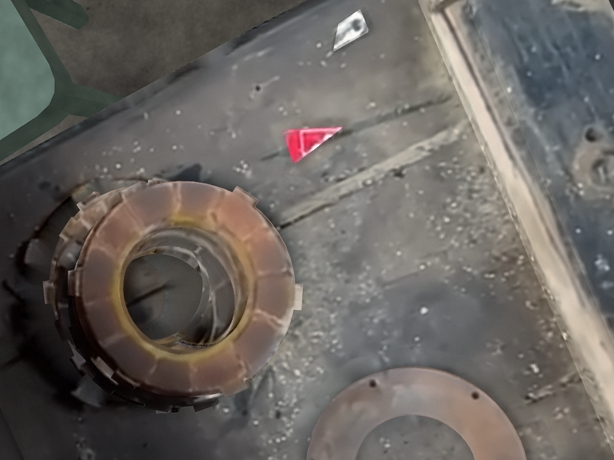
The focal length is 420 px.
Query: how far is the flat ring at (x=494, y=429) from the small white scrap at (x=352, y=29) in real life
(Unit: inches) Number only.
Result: 8.1
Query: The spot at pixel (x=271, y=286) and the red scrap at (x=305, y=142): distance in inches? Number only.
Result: 2.8
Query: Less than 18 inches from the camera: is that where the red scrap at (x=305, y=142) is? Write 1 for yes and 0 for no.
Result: 1
